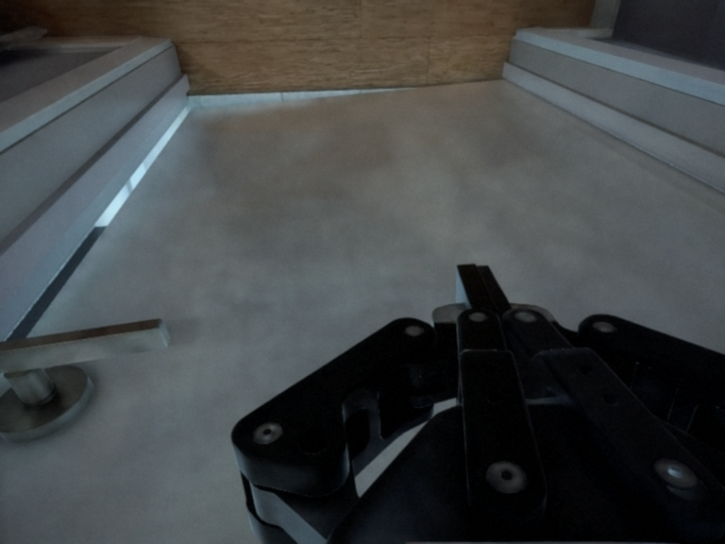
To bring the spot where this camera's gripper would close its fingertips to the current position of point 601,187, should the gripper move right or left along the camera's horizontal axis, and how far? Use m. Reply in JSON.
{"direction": "right", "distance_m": 0.285}

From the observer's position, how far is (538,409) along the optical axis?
92 mm

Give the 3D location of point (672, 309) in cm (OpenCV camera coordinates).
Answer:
(27.7, 3.3, 40.0)

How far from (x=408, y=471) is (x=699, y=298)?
444 mm

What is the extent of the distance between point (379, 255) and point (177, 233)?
273mm

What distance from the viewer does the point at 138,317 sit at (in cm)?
44.2

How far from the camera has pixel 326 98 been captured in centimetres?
111.3

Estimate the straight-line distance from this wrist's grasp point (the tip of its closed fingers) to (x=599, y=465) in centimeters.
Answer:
9.4

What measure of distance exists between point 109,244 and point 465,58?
962mm

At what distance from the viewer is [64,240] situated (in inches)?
20.19

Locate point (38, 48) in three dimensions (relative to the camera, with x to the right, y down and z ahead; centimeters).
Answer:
(-68.3, -47.0, 94.4)

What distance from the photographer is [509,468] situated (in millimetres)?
71

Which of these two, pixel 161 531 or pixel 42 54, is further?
pixel 42 54

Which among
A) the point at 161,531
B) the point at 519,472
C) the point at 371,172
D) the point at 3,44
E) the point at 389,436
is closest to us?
the point at 519,472

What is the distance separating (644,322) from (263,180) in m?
0.546

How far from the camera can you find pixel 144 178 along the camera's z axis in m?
0.751

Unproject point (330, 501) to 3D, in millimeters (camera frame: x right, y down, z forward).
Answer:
(-6, 42, 83)

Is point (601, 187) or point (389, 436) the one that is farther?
point (601, 187)

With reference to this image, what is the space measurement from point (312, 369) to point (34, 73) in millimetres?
753

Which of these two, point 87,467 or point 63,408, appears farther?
point 63,408

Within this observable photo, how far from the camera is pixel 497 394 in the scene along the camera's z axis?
8.7cm

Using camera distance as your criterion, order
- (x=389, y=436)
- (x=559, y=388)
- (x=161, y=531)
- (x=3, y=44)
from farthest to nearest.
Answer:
(x=3, y=44) > (x=161, y=531) > (x=389, y=436) > (x=559, y=388)

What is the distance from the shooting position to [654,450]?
74 mm

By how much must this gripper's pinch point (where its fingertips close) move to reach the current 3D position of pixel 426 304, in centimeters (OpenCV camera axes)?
(2.0, 2.4, 26.0)

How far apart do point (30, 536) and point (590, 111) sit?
94.7cm

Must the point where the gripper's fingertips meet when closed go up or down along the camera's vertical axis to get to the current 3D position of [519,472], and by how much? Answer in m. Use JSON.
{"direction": "down", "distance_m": 0.024}

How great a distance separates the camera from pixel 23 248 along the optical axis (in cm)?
42.2
